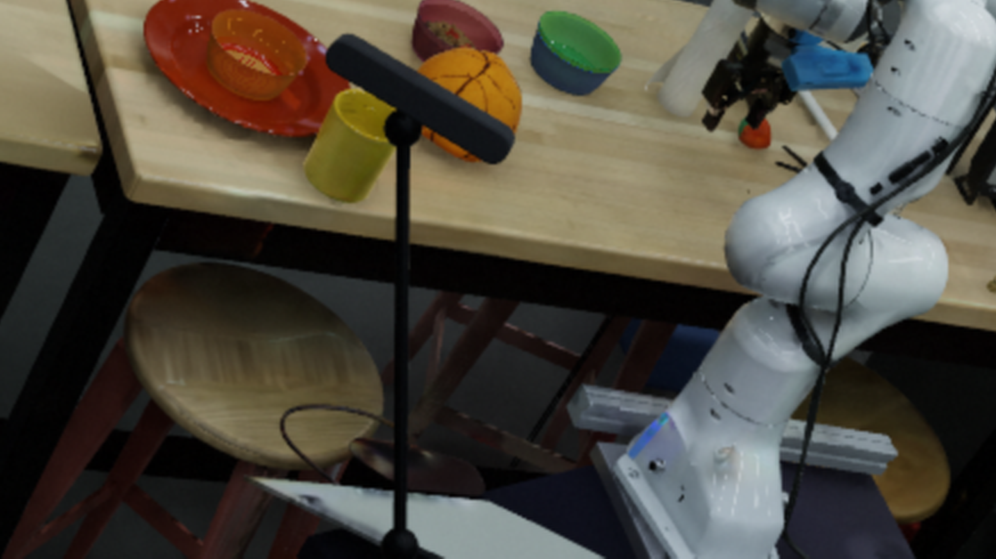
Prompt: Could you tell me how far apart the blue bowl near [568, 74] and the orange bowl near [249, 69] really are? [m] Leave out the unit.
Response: 0.5

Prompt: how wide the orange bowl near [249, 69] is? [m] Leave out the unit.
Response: 0.1

